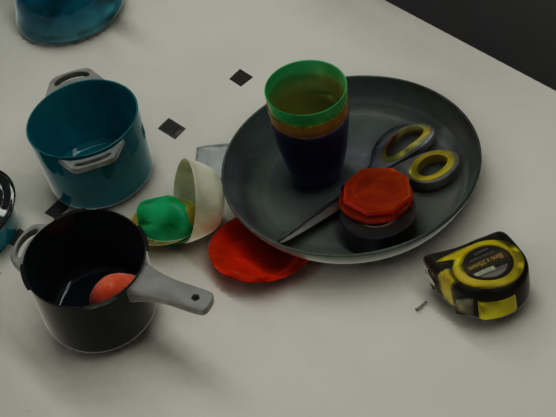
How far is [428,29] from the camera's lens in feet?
5.639

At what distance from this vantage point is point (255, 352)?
1455 mm

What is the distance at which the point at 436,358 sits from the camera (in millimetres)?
1413

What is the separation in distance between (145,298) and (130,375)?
8.0 cm

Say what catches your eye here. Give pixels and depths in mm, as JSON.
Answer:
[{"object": "black pot", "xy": [99, 237], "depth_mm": 1518}, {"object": "teal pot", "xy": [82, 168], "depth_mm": 1544}, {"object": "green cup", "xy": [314, 86], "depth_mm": 1545}]

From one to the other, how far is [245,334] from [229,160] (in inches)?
7.54

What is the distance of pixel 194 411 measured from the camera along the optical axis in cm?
142.1

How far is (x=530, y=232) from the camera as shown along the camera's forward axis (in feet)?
4.903

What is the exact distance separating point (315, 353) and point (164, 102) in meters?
0.397

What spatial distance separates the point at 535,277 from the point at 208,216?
0.310 meters

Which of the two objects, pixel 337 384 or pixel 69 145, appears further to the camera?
pixel 69 145

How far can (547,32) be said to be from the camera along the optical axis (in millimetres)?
2334

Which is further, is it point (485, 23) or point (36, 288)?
point (485, 23)

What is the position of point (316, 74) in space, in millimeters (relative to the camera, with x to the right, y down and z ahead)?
(37, -127, 1536)

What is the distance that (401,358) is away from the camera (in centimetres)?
142.0

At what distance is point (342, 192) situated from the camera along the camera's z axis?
59.95 inches

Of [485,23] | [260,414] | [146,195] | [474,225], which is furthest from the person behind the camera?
[485,23]

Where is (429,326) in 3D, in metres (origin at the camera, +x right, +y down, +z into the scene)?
(0.135, 0.105, 1.439)
